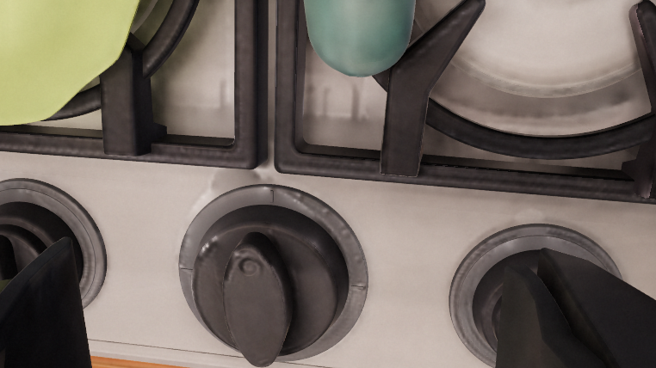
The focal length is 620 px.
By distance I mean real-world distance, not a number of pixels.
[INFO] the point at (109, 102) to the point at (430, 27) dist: 3.3 inches
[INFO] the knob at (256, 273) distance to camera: 6.6 inches
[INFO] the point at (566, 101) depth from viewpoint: 6.5 inches
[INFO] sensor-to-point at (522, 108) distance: 6.6 inches
